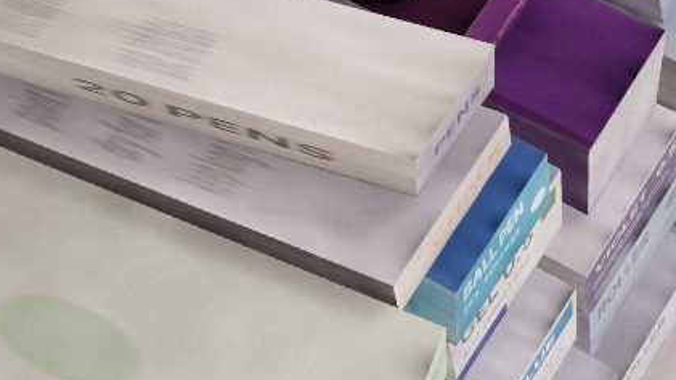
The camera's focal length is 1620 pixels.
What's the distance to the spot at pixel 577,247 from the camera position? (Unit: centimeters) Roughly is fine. 43 cm
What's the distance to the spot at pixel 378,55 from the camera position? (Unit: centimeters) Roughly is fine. 33 cm
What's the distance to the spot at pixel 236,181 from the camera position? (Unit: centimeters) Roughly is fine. 35 cm
